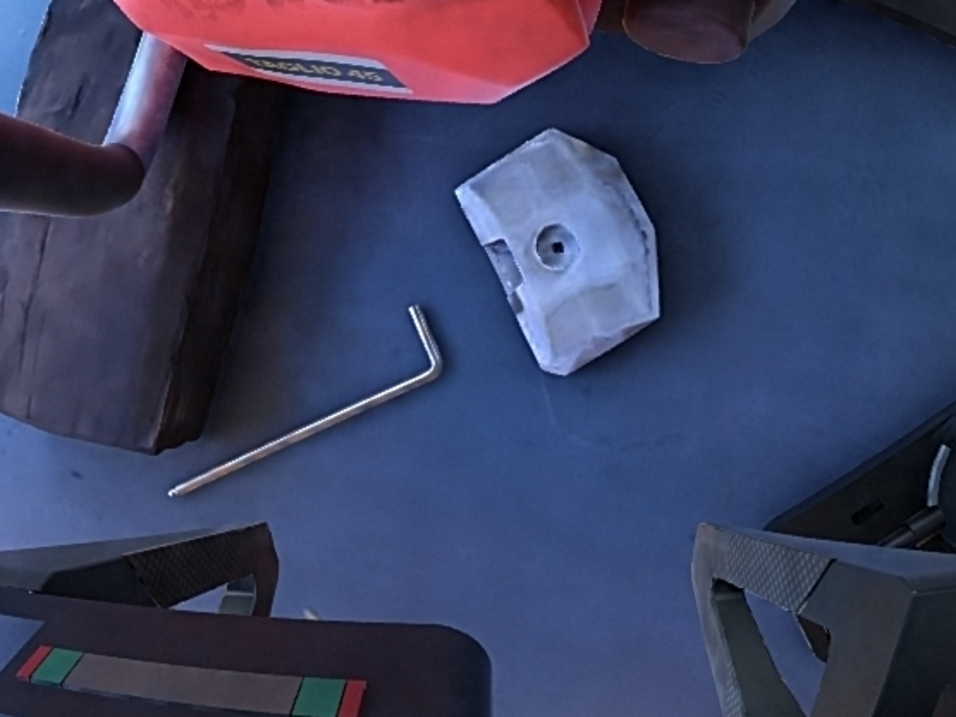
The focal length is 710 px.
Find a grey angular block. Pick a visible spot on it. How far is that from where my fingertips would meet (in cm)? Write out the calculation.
Where the fingertips would meet: pixel (483, 555), depth ≈ 14.6 cm
Grey angular block: pixel (556, 207), depth ≈ 24.2 cm
Forward = object depth − fingertip depth = 24.2 − 14.6 = 9.6 cm
Right of the fingertips ≈ 2.4 cm
Down from the fingertips ≈ -10.2 cm
Straight-line distance = √(forward² + right² + down²) = √(9.6² + 2.4² + (-10.2)²) = 14.2 cm
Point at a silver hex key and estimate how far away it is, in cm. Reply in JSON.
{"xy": [296, 437], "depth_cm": 28.4}
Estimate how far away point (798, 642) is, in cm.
27.7
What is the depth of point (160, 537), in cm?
10.6
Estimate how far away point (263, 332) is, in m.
0.284
